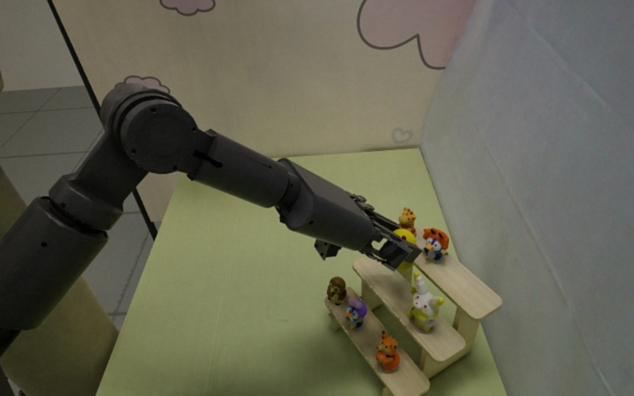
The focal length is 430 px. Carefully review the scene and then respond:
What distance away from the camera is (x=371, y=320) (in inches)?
25.59

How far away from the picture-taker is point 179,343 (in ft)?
2.281

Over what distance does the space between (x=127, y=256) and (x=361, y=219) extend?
1698 mm

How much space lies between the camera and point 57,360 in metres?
0.615

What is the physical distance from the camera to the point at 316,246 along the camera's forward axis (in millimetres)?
511

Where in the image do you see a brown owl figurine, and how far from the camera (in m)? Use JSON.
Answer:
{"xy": [339, 289], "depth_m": 0.655}

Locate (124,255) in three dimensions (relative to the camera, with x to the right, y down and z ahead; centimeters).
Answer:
(-85.1, 25.3, 188.9)

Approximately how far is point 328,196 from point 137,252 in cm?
169.3

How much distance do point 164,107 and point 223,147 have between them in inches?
2.18

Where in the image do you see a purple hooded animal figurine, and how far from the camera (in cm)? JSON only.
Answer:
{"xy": [357, 317], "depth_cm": 61.7}

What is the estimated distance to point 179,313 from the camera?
0.742 meters

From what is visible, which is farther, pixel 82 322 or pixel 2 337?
pixel 82 322

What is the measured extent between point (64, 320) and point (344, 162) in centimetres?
67.4

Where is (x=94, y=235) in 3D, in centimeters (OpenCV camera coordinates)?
(-18.9, 3.2, 36.3)

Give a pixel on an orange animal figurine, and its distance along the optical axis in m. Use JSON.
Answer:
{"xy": [390, 355], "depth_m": 0.577}

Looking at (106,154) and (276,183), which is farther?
(276,183)

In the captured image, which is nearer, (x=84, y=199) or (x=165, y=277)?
(x=84, y=199)

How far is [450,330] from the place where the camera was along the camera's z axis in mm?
571

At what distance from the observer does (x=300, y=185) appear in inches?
16.68

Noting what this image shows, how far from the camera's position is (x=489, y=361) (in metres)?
0.636
